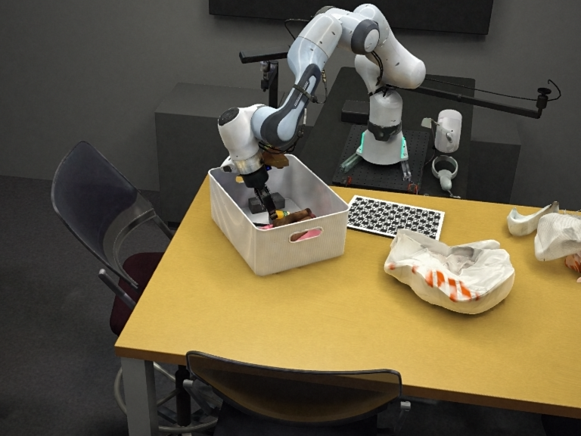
Prompt: Would the spot at x=324, y=119 be farther from the viewpoint than the controller at x=445, y=175?
Response: Yep

Prompt: What distance separates the headset at x=448, y=141 from the camera (metres)?
Response: It's about 2.6 m away.

Prompt: Estimate the distance from the camera to the spot at x=352, y=354. Measure in metres.
Response: Looks like 1.8 m.

